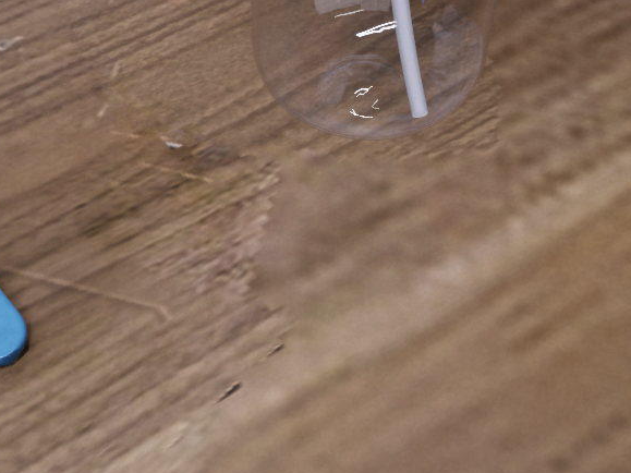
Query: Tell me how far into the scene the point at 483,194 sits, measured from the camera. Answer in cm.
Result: 22.9 cm
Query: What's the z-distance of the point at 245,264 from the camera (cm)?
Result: 21.3 cm
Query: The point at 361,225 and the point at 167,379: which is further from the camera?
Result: The point at 361,225
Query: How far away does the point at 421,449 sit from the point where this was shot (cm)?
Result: 18.2 cm
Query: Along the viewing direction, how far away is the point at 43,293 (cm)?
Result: 20.6 cm
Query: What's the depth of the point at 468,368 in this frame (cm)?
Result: 19.5 cm
